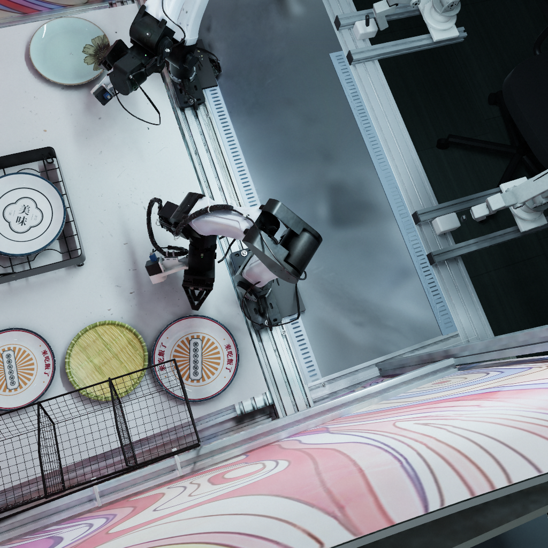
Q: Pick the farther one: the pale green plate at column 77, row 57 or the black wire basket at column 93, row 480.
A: The pale green plate
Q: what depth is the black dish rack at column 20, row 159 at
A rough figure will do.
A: 1.2 m
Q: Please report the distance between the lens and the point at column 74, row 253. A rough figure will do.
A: 1.3 m
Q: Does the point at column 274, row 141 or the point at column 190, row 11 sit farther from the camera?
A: The point at column 274, row 141
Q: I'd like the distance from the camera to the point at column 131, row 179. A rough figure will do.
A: 1.3 m
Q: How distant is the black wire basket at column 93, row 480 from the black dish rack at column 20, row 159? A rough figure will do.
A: 0.8 m
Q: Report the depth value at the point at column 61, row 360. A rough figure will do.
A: 1.2 m
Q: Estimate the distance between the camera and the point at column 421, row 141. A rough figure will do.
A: 2.4 m
